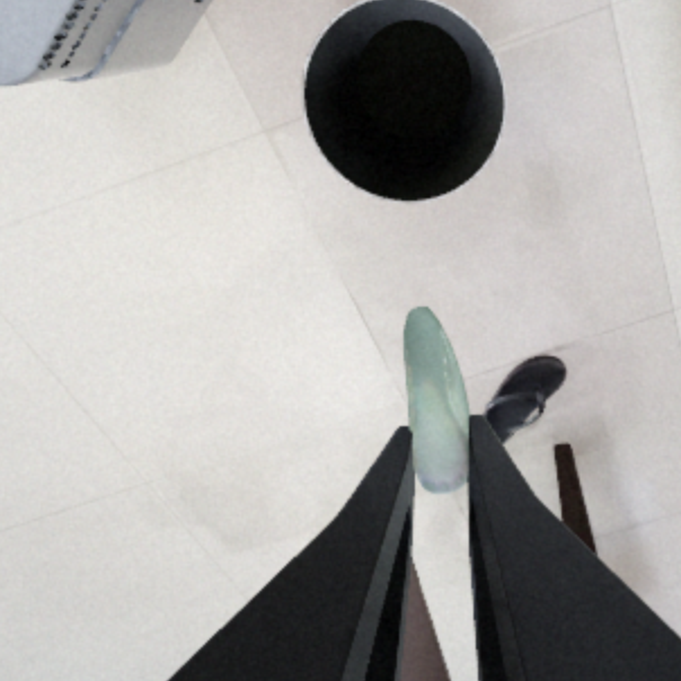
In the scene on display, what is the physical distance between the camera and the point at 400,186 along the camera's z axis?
68.3cm

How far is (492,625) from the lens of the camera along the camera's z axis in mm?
88

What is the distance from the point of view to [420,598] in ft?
3.636

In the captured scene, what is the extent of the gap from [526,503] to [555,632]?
0.88 inches

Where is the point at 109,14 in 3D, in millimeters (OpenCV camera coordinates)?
(-226, -354, 596)

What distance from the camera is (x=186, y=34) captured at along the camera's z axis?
0.780 metres

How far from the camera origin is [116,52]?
66.0 centimetres

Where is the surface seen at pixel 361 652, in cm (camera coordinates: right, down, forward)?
(0.5, 3.2, 6.3)

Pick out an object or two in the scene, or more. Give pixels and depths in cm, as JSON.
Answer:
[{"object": "dark round bin", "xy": [395, 93], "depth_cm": 82.2}]

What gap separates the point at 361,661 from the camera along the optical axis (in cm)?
6.3

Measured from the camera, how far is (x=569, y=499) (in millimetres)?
1067

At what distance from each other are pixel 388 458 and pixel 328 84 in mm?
690

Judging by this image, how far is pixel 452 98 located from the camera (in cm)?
80.6

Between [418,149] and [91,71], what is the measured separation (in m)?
0.428

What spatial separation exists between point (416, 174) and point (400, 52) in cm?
23.7
